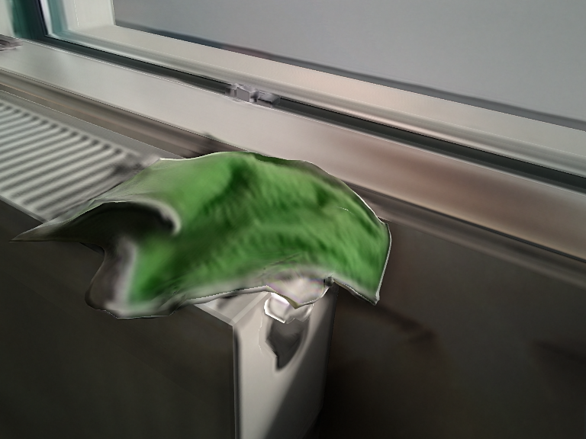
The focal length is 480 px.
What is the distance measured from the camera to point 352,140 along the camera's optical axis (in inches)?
15.77

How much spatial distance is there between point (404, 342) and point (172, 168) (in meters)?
0.226

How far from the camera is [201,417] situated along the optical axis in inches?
10.41

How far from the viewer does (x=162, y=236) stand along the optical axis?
0.225 meters

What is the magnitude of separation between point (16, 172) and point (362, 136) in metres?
0.263

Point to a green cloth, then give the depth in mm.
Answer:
(300, 246), 256 mm

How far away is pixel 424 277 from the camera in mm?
343

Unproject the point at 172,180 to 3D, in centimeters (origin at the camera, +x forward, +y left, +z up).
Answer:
(26.7, 6.7, 2.2)

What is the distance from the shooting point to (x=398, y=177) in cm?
34.7

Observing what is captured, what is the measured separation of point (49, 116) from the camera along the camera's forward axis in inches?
15.68

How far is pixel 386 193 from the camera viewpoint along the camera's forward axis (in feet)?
1.067

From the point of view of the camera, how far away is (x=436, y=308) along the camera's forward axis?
0.350m

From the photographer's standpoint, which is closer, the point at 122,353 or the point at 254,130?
the point at 122,353

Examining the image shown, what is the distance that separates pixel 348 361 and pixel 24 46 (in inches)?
21.16

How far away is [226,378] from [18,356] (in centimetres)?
27.0

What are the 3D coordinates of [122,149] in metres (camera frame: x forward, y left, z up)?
(0.353, 0.126, 0.052)

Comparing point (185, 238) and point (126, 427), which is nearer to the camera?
point (185, 238)

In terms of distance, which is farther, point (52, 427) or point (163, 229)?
point (52, 427)
